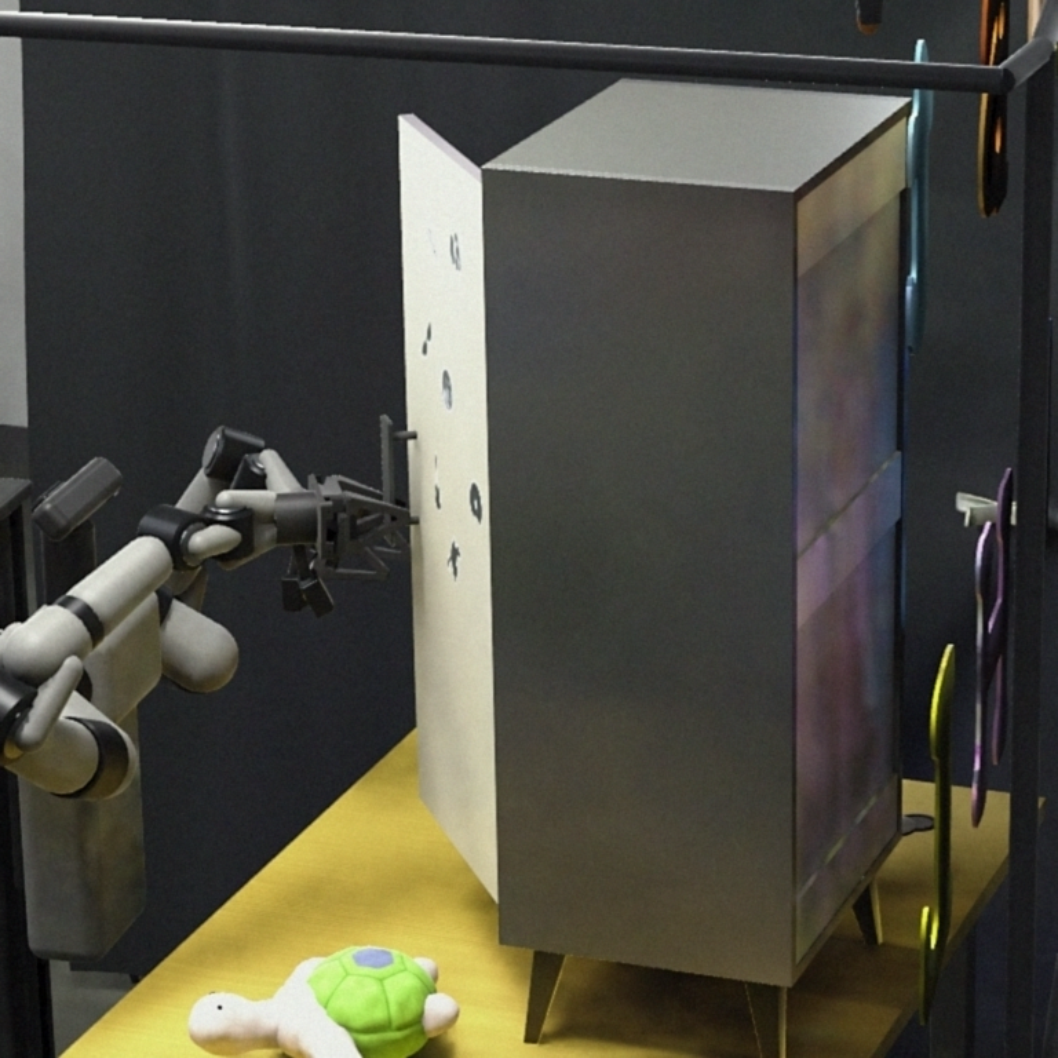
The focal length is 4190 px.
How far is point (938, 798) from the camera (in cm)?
376.7
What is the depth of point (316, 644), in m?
5.94
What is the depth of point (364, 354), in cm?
577.7
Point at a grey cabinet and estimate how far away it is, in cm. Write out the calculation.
Pixel: (741, 755)
Edge pixels: (636, 963), (648, 79)
Span in pixels = √((648 - 636)² + (963 - 79)²) = 884 px
Real span ≈ 90.7 cm
Depth = focal length × real span / span in pixels = 4190 × 90.7 / 884 = 429.9 cm
